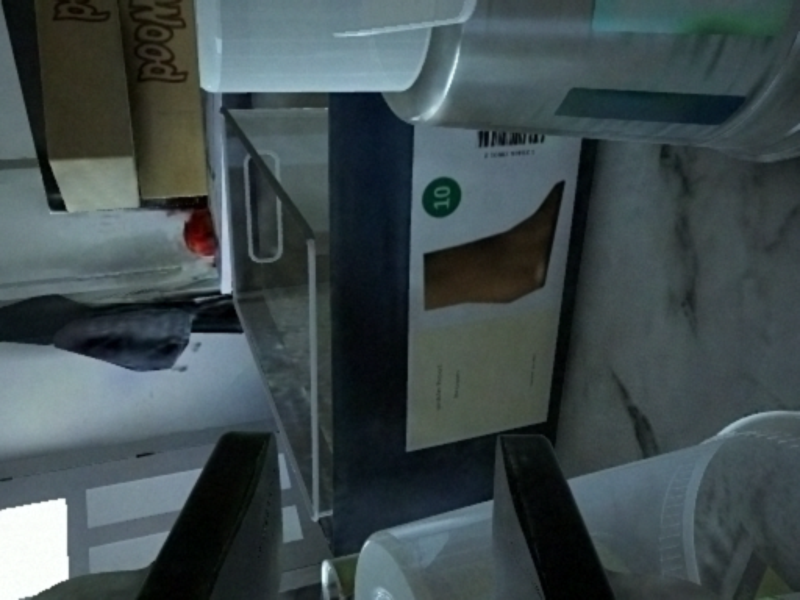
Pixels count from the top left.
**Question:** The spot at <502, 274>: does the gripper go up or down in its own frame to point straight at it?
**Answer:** down

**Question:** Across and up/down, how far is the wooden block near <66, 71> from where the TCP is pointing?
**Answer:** left by 5.9 cm, up by 5.6 cm

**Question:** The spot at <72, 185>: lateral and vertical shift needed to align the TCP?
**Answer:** left by 6.0 cm, up by 3.5 cm

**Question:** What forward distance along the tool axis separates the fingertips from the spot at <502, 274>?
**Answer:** ~22.5 cm

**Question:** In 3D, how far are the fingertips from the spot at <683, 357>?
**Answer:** ~21.1 cm

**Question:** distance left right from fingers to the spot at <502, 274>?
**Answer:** right by 4.6 cm

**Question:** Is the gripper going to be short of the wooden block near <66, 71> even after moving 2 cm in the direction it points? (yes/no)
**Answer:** yes

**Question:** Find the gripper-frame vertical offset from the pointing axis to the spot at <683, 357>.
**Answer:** down by 4.7 cm

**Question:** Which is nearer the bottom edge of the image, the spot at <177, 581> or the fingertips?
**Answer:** the spot at <177, 581>

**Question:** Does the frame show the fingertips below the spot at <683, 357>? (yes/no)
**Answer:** yes

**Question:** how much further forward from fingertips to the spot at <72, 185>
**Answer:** ~5.3 cm

